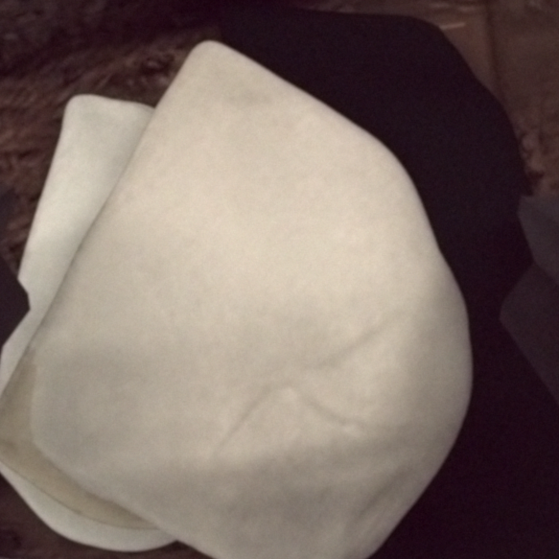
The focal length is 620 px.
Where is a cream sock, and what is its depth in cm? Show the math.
Pixel: (206, 387)
Edges: (163, 531), (378, 141)
Size in the image = √((378 − 163)² + (531 − 141)²) = 445 px
Actual size ≈ 7.8 cm
Distance = focal length × actual size / size in the image = 620 × 7.8 / 445 = 10.9 cm
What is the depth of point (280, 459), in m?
0.106
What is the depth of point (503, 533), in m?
0.121
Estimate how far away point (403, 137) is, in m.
0.108
